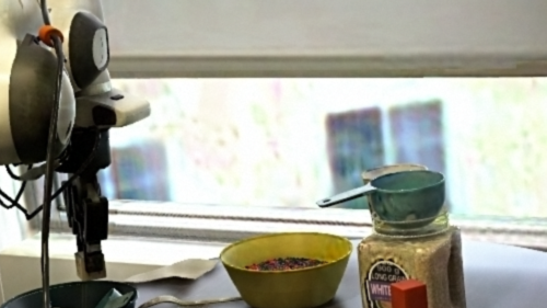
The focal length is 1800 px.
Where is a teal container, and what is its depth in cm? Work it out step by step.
Pixel: (419, 202)
Opposite edges: (333, 195), (445, 195)
Span in the image = 445 - 333 = 112 px
Real span: about 13.0 cm
Depth = focal length * real span / span in the image = 1800 * 13.0 / 112 = 208.9 cm
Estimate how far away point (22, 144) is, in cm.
163.1
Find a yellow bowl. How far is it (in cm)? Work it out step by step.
Pixel: (319, 278)
Opposite edges: (228, 275), (345, 268)
Span in the image = sqrt((345 - 228)^2 + (275 - 268)^2) = 117 px
Real span: about 15.0 cm
Depth = focal length * real span / span in the image = 1800 * 15.0 / 117 = 230.8 cm
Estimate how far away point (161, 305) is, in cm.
241.0
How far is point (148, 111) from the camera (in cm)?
213.8
